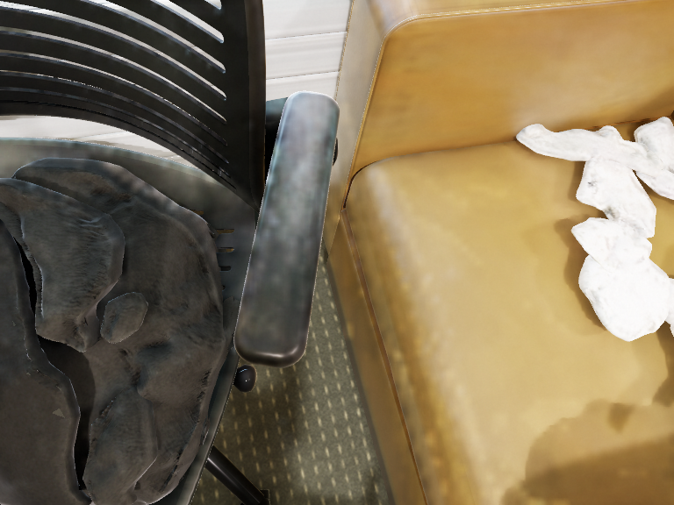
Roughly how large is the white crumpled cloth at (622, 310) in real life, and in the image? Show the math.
Physical size ~ 9.8 cm
Edges: (621, 339), (626, 260)
Size in pixels = sqrt((626 - 621)**2 + (339 - 260)**2) = 79 px
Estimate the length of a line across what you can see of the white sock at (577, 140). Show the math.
Physical size ~ 19.3 cm
Edges: (521, 129), (658, 157)
Size in pixels = sqrt((658 - 521)**2 + (157 - 129)**2) = 140 px
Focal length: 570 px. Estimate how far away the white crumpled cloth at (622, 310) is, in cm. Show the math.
Depth = focal length * physical size / size in pixels = 570 * 9.8 / 79 = 70.7 cm
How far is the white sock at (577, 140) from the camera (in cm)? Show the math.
Depth = focal length * physical size / size in pixels = 570 * 19.3 / 140 = 78.6 cm
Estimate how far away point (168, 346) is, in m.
0.559
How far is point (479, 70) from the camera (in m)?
0.671
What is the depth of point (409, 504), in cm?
83.2
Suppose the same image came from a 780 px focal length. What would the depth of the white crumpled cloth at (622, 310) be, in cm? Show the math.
Depth = focal length * physical size / size in pixels = 780 * 9.8 / 79 = 96.8 cm
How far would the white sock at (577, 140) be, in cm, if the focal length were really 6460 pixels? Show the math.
Depth = focal length * physical size / size in pixels = 6460 * 19.3 / 140 = 890.6 cm
